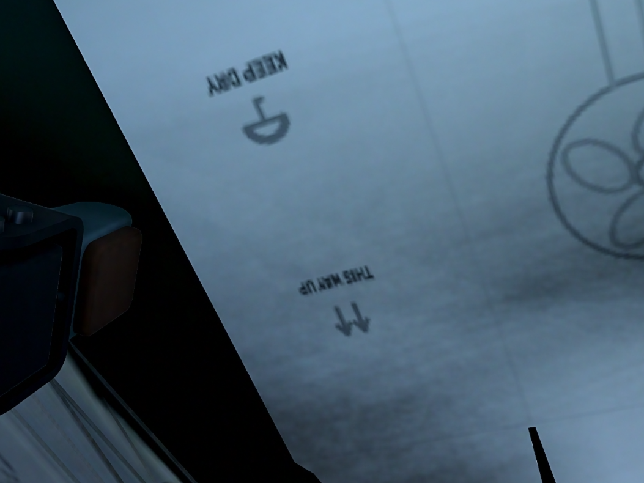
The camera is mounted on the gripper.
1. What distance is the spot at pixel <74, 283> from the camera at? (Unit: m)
Depth: 0.125 meters.
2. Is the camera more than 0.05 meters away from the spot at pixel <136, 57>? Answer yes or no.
yes
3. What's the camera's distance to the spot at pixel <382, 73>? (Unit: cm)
About 11.1 centimeters from the camera.
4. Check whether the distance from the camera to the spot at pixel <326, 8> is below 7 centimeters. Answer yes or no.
no
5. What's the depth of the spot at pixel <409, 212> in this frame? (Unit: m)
I'd estimate 0.122 meters.
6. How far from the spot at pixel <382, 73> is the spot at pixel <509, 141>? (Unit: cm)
Roughly 2.4 centimeters.
